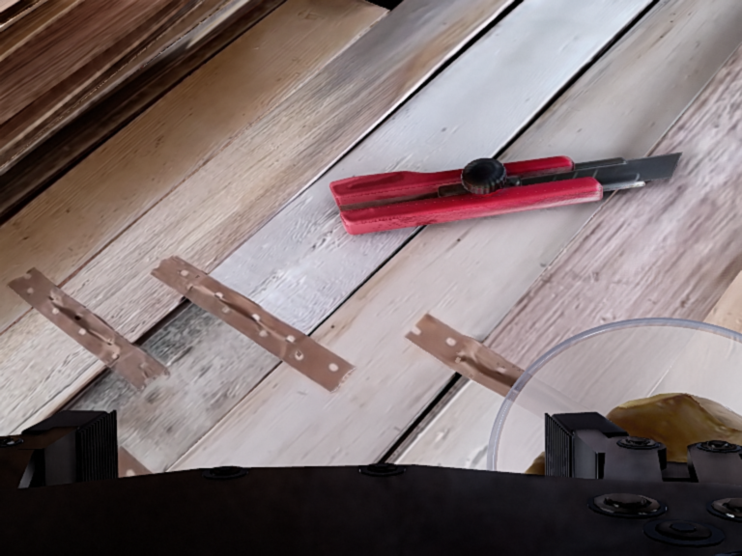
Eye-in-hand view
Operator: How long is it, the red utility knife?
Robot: 180 mm, roughly.
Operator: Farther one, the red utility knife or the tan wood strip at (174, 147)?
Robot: Farther: the tan wood strip
